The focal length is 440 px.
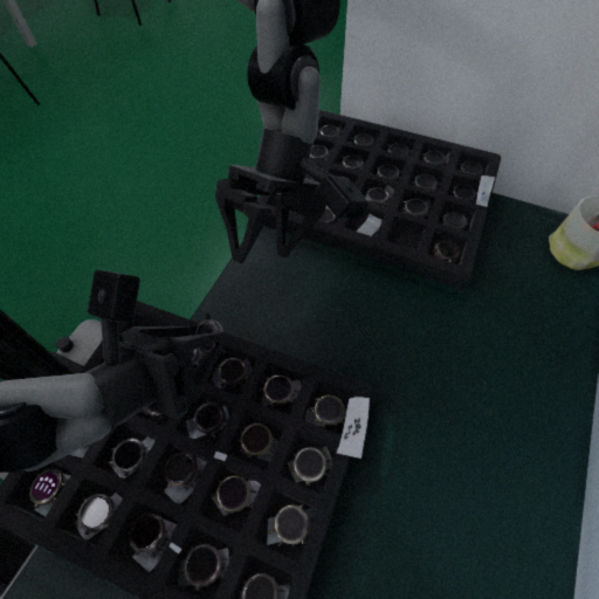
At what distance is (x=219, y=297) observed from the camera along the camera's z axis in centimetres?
68.9

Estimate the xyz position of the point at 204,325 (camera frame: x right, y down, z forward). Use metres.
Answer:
(-0.108, 0.030, 0.494)

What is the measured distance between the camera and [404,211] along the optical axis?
759 mm

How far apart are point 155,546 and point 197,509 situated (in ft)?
0.193

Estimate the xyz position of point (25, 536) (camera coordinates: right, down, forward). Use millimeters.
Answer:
(-304, 262, 482)

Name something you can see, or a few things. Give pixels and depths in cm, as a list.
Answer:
- white label (353, 433): 53.0 cm
- round watch (206, 418): 56.1 cm
- dark grey tray (400, 240): 73.2 cm

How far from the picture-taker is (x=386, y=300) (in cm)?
68.1

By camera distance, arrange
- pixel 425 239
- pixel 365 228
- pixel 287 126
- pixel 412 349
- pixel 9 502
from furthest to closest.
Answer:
pixel 365 228 > pixel 425 239 > pixel 412 349 > pixel 9 502 > pixel 287 126

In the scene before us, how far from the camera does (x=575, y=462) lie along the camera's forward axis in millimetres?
547

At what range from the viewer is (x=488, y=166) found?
2.587 ft

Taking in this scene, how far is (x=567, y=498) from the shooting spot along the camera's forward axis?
1.721 ft

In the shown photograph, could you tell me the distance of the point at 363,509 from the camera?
52.2cm

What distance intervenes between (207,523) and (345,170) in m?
0.602

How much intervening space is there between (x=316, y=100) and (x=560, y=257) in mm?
504

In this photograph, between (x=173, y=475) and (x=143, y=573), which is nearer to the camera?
(x=143, y=573)

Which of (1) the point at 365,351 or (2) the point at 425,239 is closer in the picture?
(1) the point at 365,351

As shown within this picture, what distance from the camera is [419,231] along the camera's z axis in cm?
73.1

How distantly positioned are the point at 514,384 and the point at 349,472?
261 millimetres
